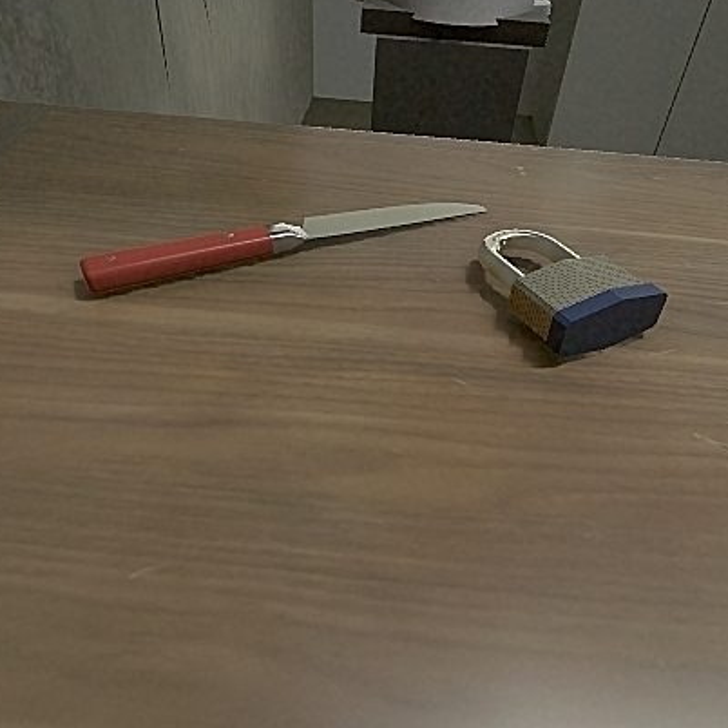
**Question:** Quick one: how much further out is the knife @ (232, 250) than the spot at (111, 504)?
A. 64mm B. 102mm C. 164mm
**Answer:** B. 102mm

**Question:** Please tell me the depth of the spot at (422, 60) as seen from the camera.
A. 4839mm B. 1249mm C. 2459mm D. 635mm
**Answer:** D. 635mm

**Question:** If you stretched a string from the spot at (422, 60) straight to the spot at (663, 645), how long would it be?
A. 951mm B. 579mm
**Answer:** B. 579mm

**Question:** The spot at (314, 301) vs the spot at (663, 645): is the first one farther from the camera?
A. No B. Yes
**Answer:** B. Yes

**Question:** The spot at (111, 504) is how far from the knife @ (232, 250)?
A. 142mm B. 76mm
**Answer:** A. 142mm

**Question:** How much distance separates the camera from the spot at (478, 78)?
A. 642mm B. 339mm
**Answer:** A. 642mm

